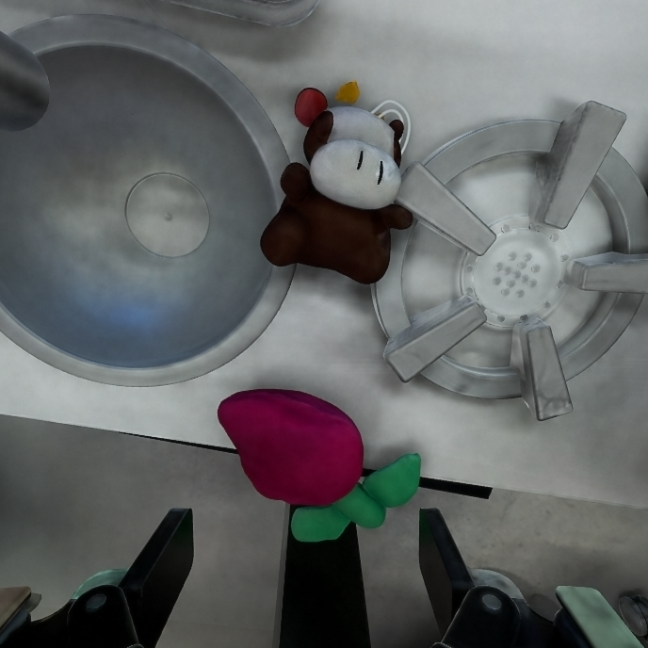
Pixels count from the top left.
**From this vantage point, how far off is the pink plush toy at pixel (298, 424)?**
It's 17.8 cm away.

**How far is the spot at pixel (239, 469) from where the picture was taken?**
Roughly 74.1 cm.

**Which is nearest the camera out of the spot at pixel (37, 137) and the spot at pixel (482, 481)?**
The spot at pixel (37, 137) is closest.

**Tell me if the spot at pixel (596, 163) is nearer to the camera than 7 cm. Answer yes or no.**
No.

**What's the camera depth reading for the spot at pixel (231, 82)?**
Depth: 16.6 cm.

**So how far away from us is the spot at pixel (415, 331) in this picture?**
Somewhere near 18.3 cm.

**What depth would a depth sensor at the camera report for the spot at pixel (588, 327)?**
About 19.9 cm from the camera.

